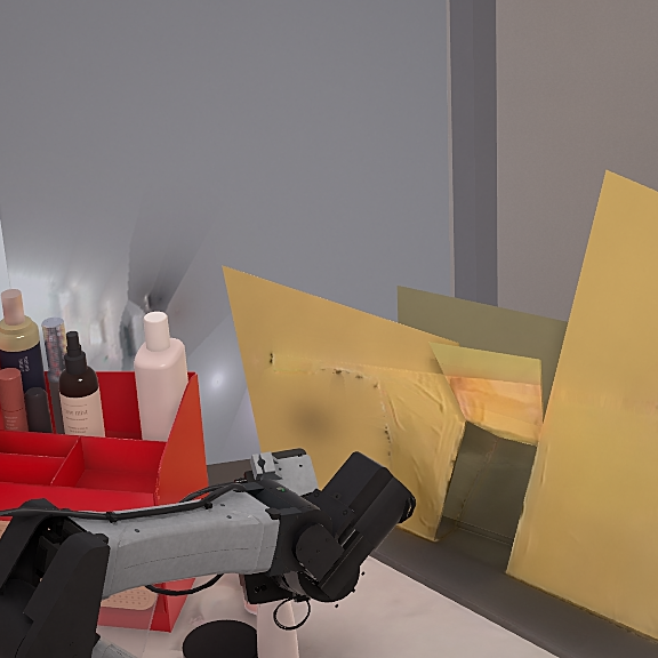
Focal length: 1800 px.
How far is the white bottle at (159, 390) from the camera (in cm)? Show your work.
True size: about 5.3 cm
Edge pixels: (137, 393), (185, 388)
Size in pixels = sqrt((185 - 137)^2 + (393 - 388)^2) = 48 px
Depth = focal length * true size / size in pixels = 1800 * 5.3 / 48 = 198.8 cm
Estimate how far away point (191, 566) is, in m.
1.430
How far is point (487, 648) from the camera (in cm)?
185.7
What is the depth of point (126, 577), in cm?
138.3
